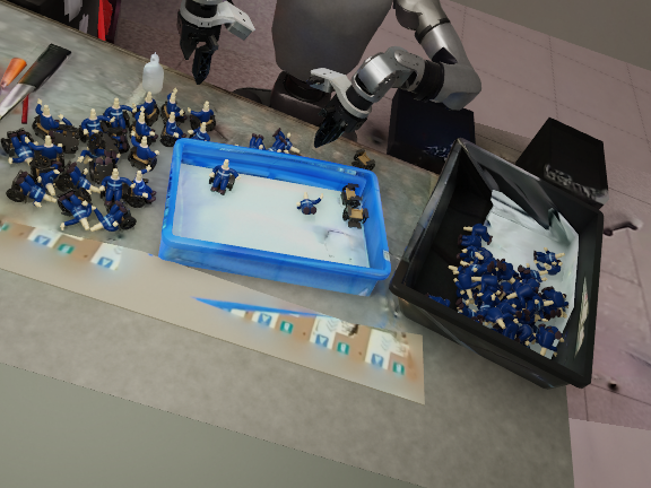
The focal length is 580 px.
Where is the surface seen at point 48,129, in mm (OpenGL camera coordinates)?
(-452, 188, -983)

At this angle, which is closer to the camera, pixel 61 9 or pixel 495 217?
pixel 495 217

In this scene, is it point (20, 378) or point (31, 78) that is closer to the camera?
point (20, 378)

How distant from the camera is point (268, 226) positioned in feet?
3.340

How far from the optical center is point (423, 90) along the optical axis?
3.247 feet

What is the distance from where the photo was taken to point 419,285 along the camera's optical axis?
1042mm

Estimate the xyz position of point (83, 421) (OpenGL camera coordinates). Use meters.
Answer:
(-0.299, -0.220, -0.741)

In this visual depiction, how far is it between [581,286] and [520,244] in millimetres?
171

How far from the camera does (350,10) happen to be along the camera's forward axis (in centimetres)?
106.9

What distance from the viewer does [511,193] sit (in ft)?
3.957

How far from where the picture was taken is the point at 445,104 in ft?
3.439

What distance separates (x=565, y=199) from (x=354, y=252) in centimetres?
46.3

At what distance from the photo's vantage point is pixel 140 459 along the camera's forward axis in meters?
0.733

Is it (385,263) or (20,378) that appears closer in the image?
(20,378)

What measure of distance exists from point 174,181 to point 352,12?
0.452 m

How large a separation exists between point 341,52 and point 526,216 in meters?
0.515

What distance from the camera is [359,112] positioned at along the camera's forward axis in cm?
97.9
